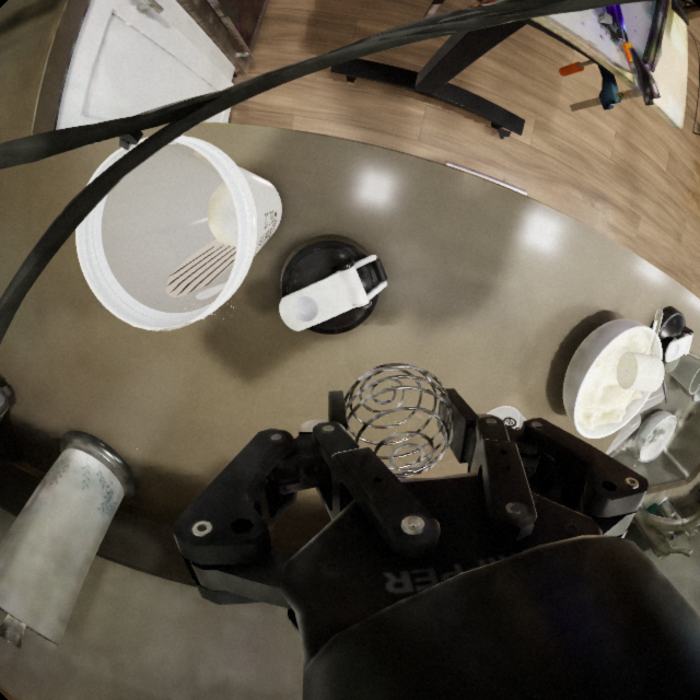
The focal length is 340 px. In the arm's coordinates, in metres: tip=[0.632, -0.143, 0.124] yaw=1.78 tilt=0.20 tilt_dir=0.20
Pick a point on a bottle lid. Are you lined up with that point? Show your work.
Bottle lid: pixel (319, 296)
Spot straight below the gripper: (363, 305)
Gap right in the image ≈ -0.040 m
Gap up in the image ≈ 0.015 m
Image right, in the arm's axes = (cos(yaw), sin(yaw)) = (cos(1.78), sin(1.78)) = (-0.208, 0.978)
Image up, in the arm's axes = (-sin(yaw), cos(yaw)) = (-0.978, -0.208)
Move = gap right × image right + gap up × image up = -0.040 × (-0.208, 0.978) + 0.015 × (-0.978, -0.208) = (-0.006, -0.042) m
New position = tip + move = (0.632, -0.143) + (-0.006, -0.042) = (0.626, -0.185) m
Distance to move = √((-0.006)² + (-0.042)²) = 0.042 m
Lined up (within 0.02 m)? 0.042 ≥ 0.02, so no
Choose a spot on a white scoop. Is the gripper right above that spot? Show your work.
White scoop: pixel (631, 364)
Spot straight below the gripper: (363, 305)
Gap right in the image ≈ 0.309 m
Gap up in the image ≈ -0.039 m
Image right, in the arm's axes = (cos(yaw), sin(yaw)) = (cos(1.78), sin(1.78)) = (-0.208, 0.978)
Image up, in the arm's axes = (-sin(yaw), cos(yaw)) = (-0.978, -0.208)
Move = gap right × image right + gap up × image up = 0.309 × (-0.208, 0.978) + (-0.039) × (-0.978, -0.208) = (-0.026, 0.310) m
New position = tip + move = (0.632, -0.143) + (-0.026, 0.310) = (0.606, 0.167) m
Distance to move = √((-0.026)² + 0.310²) = 0.311 m
Lined up (within 0.02 m)? 0.311 ≥ 0.02, so no
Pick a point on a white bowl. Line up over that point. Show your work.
White bowl: pixel (572, 375)
Spot straight below the gripper: (363, 305)
Gap right in the image ≈ 0.249 m
Gap up in the image ≈ -0.071 m
Image right, in the arm's axes = (cos(yaw), sin(yaw)) = (cos(1.78), sin(1.78)) = (-0.208, 0.978)
Image up, in the arm's axes = (-sin(yaw), cos(yaw)) = (-0.978, -0.208)
Move = gap right × image right + gap up × image up = 0.249 × (-0.208, 0.978) + (-0.071) × (-0.978, -0.208) = (0.018, 0.258) m
New position = tip + move = (0.632, -0.143) + (0.018, 0.258) = (0.650, 0.115) m
Distance to move = √(0.018² + 0.258²) = 0.259 m
Lined up to begin with (within 0.02 m)? 0.259 ≥ 0.02, so no
